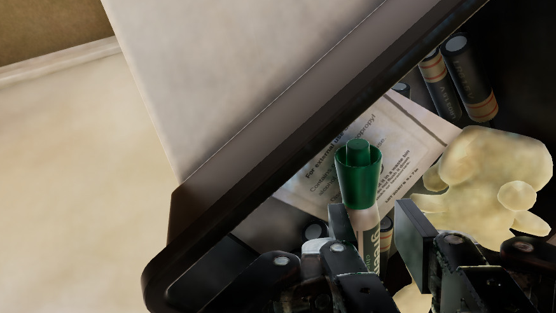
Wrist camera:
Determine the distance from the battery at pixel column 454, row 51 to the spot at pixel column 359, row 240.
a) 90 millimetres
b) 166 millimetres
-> a) 90 millimetres
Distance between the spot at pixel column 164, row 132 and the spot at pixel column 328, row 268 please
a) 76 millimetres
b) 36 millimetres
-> a) 76 millimetres
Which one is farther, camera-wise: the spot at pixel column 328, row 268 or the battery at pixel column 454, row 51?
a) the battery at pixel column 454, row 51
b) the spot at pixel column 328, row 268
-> a) the battery at pixel column 454, row 51
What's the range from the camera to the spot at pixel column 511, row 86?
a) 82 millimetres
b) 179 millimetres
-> b) 179 millimetres
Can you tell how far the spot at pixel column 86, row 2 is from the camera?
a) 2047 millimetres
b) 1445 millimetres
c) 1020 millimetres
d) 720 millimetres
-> c) 1020 millimetres
